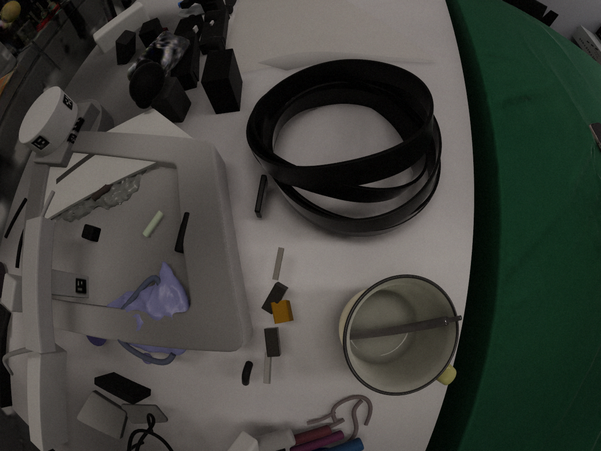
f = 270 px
Which is nearer to the camera, would you say: the spot at pixel (325, 25) or the small rod at (366, 334)? Tell me briefly.
Closer: the small rod at (366, 334)
Which is nearer to the camera, would you say: the spot at pixel (170, 113) or the black hoop at (372, 167)? Tell me briefly.
Closer: the black hoop at (372, 167)
Which is nearer to the camera, would you say: the spot at pixel (373, 304) or the spot at pixel (338, 174)? Tell me briefly.
Closer: the spot at pixel (338, 174)
What distance is the spot at pixel (546, 240) from the camera at? Tell me briefly.
10.2 inches or so.
I'd like the distance from the camera to the spot at pixel (553, 221). Tell me briefly.
That's 10.3 inches.
Please report the distance between the lens and the spot at pixel (269, 172). Tell me briefly.
About 10.3 inches from the camera.
